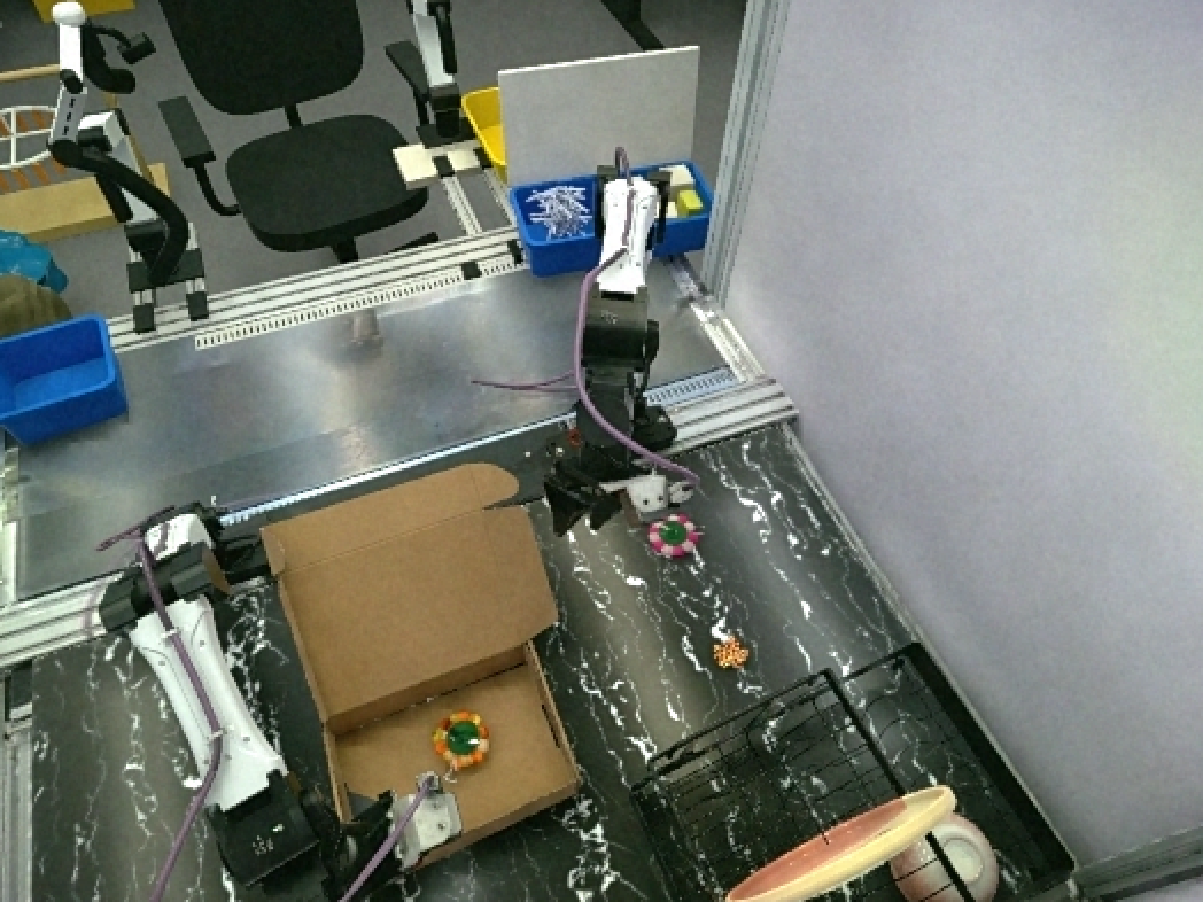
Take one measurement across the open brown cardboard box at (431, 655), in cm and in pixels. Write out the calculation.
Physical size ~ 41.3 cm
Edge pixels: (386, 489), (482, 837)
Size in pixels = sqrt((482 - 386)**2 + (837 - 489)**2) = 361 px
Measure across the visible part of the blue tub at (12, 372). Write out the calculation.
Physical size ~ 17.7 cm
Edge pixels: (33, 330), (62, 433)
Size in pixels = sqrt((62 - 33)**2 + (433 - 330)**2) = 107 px
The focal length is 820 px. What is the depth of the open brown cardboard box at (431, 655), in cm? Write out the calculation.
Depth = focal length * physical size / size in pixels = 820 * 41.3 / 361 = 93.8 cm
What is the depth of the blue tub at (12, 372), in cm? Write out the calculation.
Depth = focal length * physical size / size in pixels = 820 * 17.7 / 107 = 135.6 cm
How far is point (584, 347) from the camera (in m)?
0.88
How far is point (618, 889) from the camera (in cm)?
93.0
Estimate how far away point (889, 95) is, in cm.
94.4
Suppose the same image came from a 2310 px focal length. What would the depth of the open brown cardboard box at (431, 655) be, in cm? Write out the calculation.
Depth = focal length * physical size / size in pixels = 2310 * 41.3 / 361 = 264.3 cm
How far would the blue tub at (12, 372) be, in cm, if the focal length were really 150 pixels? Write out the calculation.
Depth = focal length * physical size / size in pixels = 150 * 17.7 / 107 = 24.8 cm
